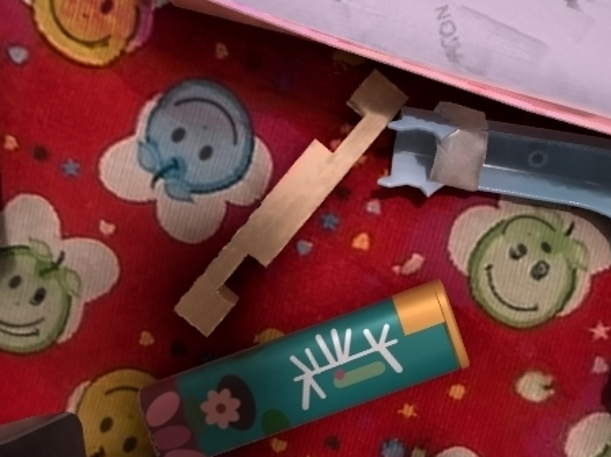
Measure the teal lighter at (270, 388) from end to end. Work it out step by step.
True size ≈ 7.9 cm
Endpoints: (148, 433), (455, 321)
Size in pixels = √((455 - 148)² + (433 - 321)²) = 327 px
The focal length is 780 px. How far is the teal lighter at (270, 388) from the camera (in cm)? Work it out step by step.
Depth = focal length × true size / size in pixels = 780 × 7.9 / 327 = 18.8 cm
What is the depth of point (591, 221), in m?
0.197
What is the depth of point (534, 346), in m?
0.199
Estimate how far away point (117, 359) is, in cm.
20.0
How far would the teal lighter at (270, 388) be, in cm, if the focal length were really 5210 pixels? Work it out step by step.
Depth = focal length × true size / size in pixels = 5210 × 7.9 / 327 = 125.9 cm
